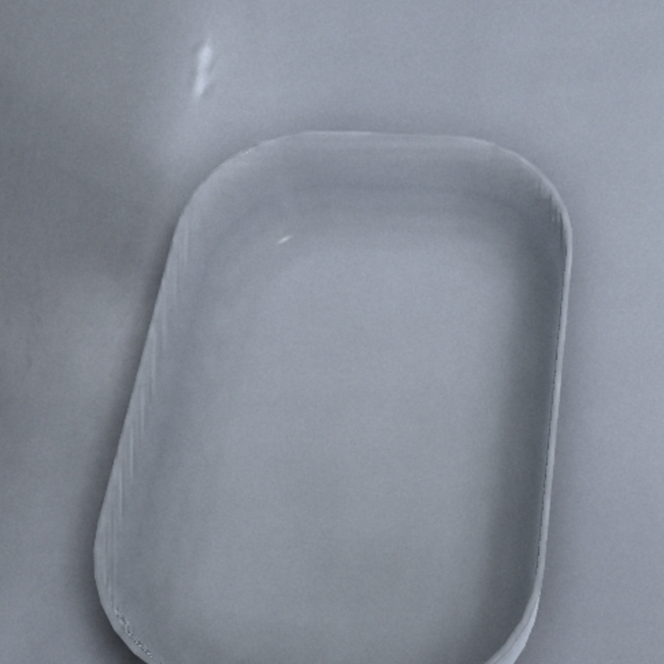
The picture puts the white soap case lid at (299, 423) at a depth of 255 millimetres.
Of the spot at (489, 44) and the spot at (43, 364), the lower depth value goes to the spot at (43, 364).
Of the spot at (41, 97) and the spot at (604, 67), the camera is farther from the spot at (604, 67).
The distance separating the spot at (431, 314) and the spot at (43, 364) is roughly 82 millimetres.
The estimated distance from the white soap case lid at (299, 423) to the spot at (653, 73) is 114 millimetres.
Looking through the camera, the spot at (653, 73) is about 281 millimetres away.
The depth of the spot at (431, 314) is 264 millimetres.
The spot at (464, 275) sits 268 millimetres from the camera.
